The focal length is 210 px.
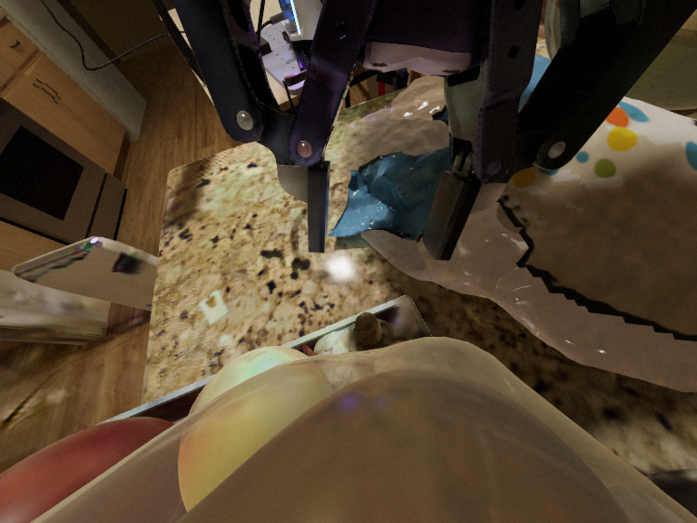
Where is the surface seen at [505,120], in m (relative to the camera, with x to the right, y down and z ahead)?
(0.050, -0.045, 0.067)

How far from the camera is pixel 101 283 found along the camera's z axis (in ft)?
3.039

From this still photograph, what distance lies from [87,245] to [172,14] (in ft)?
3.774

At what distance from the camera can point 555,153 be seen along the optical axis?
2.80 inches

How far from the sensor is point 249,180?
317 mm

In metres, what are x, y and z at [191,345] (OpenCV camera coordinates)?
(-0.163, 0.087, 0.218)

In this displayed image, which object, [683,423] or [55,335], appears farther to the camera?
[55,335]

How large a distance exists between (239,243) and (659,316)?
1.222 feet

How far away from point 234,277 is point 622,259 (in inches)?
13.22

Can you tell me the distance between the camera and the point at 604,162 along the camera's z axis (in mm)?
142

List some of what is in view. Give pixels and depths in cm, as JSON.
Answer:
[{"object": "beige panel", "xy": [105, 264], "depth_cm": 85.4}]

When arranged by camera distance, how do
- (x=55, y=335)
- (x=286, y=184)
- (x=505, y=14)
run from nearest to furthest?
(x=505, y=14), (x=286, y=184), (x=55, y=335)

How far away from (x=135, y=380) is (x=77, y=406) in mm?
314

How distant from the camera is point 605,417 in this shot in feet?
0.501

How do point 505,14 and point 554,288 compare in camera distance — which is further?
point 554,288

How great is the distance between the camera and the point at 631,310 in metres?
0.143

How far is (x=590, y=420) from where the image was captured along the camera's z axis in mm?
153

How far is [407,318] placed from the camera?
0.579 feet
